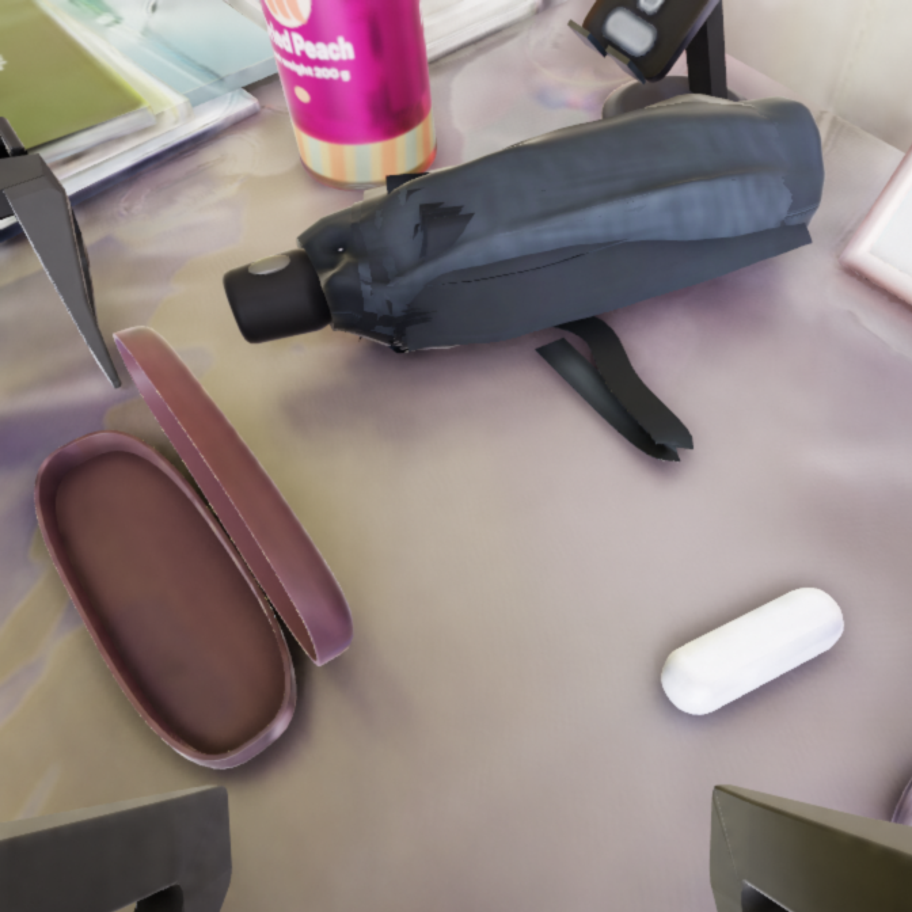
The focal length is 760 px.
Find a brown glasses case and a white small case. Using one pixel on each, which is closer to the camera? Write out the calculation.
Brown glasses case: at (133, 498), depth ≈ 30.6 cm
White small case: at (778, 629), depth ≈ 25.9 cm
Compare the depths: 25.9 < 30.6
Answer: white small case
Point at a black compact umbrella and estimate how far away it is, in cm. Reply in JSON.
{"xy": [430, 257], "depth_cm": 30.8}
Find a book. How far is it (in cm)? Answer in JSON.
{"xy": [458, 44], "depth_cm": 50.6}
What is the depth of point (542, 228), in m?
0.315
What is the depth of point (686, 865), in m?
0.235
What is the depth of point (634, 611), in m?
0.282
